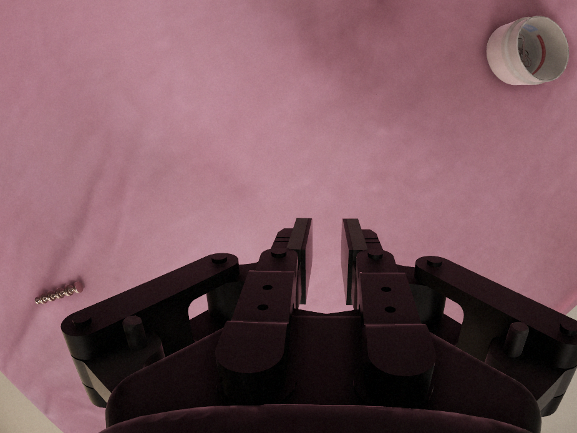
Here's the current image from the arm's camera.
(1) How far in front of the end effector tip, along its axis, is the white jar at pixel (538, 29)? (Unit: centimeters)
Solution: 10.2 cm.
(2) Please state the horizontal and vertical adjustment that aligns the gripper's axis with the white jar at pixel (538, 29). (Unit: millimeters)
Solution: Right: 157 mm; up: 122 mm.
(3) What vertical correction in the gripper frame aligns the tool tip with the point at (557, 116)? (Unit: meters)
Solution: Up: 0.057 m.
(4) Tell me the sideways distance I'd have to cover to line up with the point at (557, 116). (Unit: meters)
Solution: Right: 0.194 m.
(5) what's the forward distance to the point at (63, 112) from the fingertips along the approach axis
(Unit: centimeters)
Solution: 12.2 cm.
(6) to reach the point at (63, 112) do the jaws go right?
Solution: No.
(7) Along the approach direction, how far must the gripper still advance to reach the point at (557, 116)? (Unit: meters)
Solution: 0.126 m.
